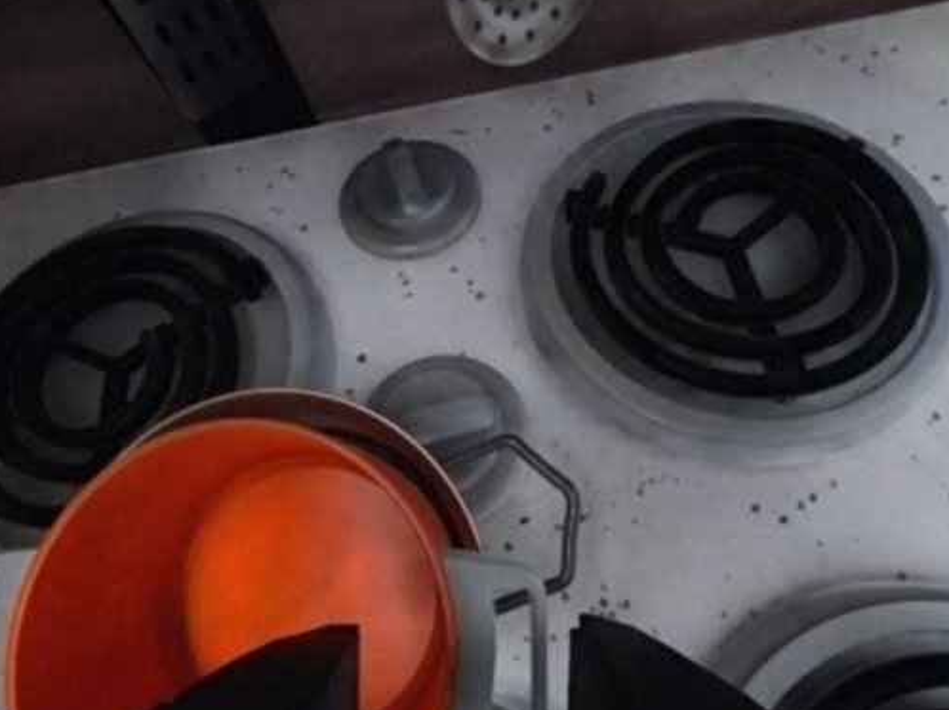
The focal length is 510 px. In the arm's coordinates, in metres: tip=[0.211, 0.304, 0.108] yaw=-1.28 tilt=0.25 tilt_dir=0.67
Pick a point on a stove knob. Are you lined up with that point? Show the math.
Stove knob: pixel (425, 191)
Going straight down, the gripper lands at: (476, 678)
Error right in the picture ≈ -0.022 m
Error up in the picture ≈ 0.147 m
Picture right, in the arm's axes = (cos(yaw), sin(yaw)) = (cos(-1.28), sin(-1.28)) = (0.287, -0.958)
Picture up, in the arm's axes = (-sin(yaw), cos(yaw)) = (0.958, 0.287)
Move = error right × picture right + error up × picture up = -0.022 × (0.287, -0.958) + 0.147 × (0.958, 0.287) = (0.135, 0.063) m
New position = tip + move = (0.211, 0.304) + (0.135, 0.063) = (0.346, 0.367) m
Distance to move = √(0.135² + 0.063²) = 0.149 m
Lined up (within 0.02 m)? 0.149 ≥ 0.02, so no
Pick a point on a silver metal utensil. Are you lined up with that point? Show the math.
Silver metal utensil: pixel (502, 52)
Going straight down, the gripper lands at: (476, 678)
Error right in the picture ≈ 0.008 m
Error up in the picture ≈ 0.187 m
Picture right, in the arm's axes = (cos(yaw), sin(yaw)) = (cos(-1.28), sin(-1.28)) = (0.287, -0.958)
Picture up, in the arm's axes = (-sin(yaw), cos(yaw)) = (0.958, 0.287)
Move = error right × picture right + error up × picture up = 0.008 × (0.287, -0.958) + 0.187 × (0.958, 0.287) = (0.181, 0.046) m
New position = tip + move = (0.211, 0.304) + (0.181, 0.046) = (0.392, 0.350) m
Distance to move = √(0.181² + 0.046²) = 0.187 m
Lined up (within 0.02 m)? 0.187 ≥ 0.02, so no
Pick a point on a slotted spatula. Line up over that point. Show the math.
Slotted spatula: pixel (212, 31)
Going straight down, the gripper lands at: (476, 678)
Error right in the picture ≈ -0.078 m
Error up in the picture ≈ 0.171 m
Picture right, in the arm's axes = (cos(yaw), sin(yaw)) = (cos(-1.28), sin(-1.28)) = (0.287, -0.958)
Picture up, in the arm's axes = (-sin(yaw), cos(yaw)) = (0.958, 0.287)
Move = error right × picture right + error up × picture up = -0.078 × (0.287, -0.958) + 0.171 × (0.958, 0.287) = (0.141, 0.124) m
New position = tip + move = (0.211, 0.304) + (0.141, 0.124) = (0.352, 0.428) m
Distance to move = √(0.141² + 0.124²) = 0.188 m
Lined up before the move (within 0.02 m)? 0.188 ≥ 0.02, so no
